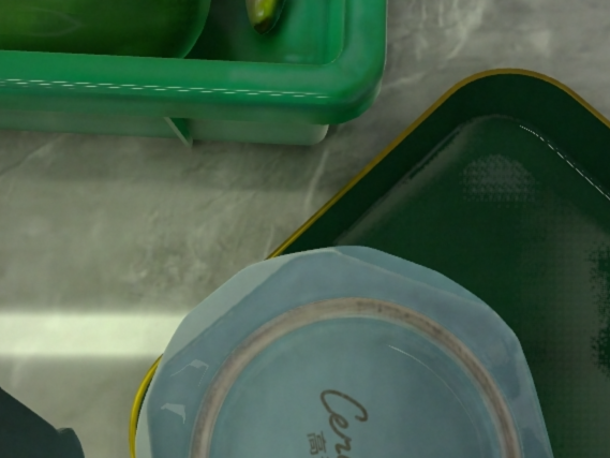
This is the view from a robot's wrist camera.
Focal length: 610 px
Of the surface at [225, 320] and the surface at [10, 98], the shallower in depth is the surface at [225, 320].
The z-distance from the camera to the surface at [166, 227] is 216 millimetres.
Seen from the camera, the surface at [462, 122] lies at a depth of 220 millimetres.
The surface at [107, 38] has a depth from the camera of 177 millimetres.
